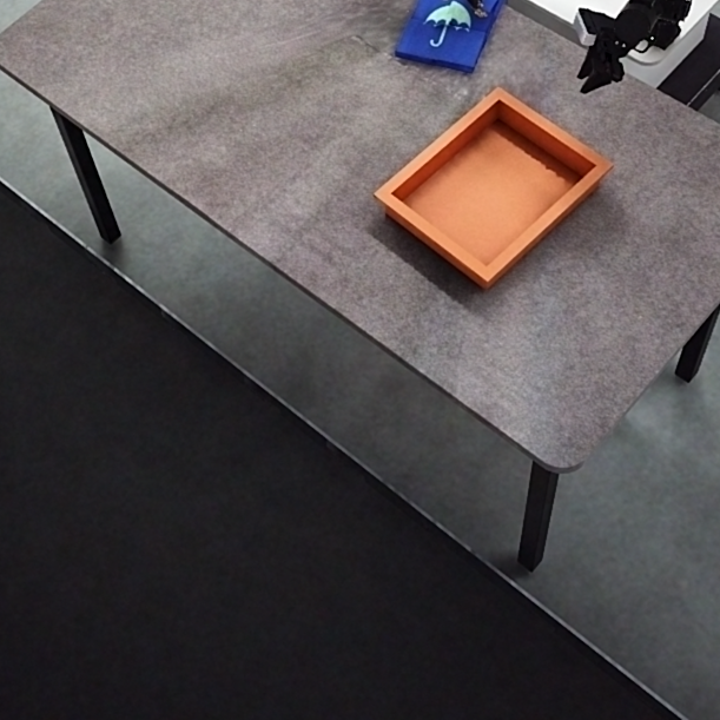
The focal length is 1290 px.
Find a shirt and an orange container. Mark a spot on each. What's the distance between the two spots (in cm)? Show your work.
Shirt: pixel (433, 18), depth: about 267.2 cm
Orange container: pixel (516, 185), depth: about 245.8 cm
Difference across the image: about 38.3 cm
Depth difference = 267.2 - 245.8 = 21.4 cm
Straight-line distance = sqrt(difference across the image^2 + depth difference^2) = sqrt(38.3^2 + 21.4^2) = 43.9 cm
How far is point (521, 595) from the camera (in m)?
2.736
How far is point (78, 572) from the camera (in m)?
2.931
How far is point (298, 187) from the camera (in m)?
2.513
